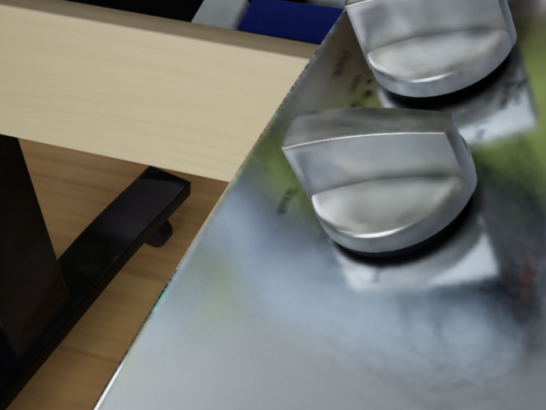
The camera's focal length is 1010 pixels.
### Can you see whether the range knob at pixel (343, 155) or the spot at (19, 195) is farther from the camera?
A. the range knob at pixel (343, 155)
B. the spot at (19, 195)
B

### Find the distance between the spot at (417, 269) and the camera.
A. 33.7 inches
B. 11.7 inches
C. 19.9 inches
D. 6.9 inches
B

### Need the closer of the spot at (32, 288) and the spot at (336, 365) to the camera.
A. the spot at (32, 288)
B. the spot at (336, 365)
B

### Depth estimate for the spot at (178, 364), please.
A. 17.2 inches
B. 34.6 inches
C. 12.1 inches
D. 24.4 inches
C

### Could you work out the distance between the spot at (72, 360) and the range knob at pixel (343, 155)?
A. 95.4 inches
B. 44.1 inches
B

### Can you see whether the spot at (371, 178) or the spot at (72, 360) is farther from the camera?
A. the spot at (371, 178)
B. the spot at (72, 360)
B

